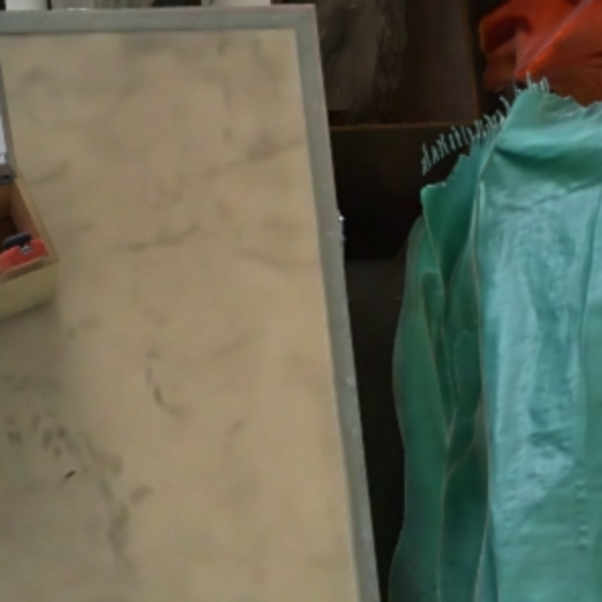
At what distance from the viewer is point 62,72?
1.71m

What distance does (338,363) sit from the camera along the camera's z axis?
167.9cm

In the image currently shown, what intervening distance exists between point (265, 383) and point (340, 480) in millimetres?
95

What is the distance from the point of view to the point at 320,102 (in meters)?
1.74

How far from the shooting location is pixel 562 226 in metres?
1.70

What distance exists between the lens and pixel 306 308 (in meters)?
1.69

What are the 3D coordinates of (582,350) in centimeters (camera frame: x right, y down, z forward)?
(21.1, 3.7, 160.5)

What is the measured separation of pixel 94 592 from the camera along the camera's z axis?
1.60 metres

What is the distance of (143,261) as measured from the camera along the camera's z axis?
1.68 metres

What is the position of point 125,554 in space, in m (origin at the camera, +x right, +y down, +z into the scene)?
(-0.132, 0.190, 1.615)

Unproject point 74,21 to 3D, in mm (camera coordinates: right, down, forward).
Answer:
(-181, -224, 1724)

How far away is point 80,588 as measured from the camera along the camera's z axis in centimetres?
160.4

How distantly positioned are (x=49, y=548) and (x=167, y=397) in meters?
0.15

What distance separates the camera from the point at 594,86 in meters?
2.01

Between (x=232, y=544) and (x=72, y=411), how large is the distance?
158mm
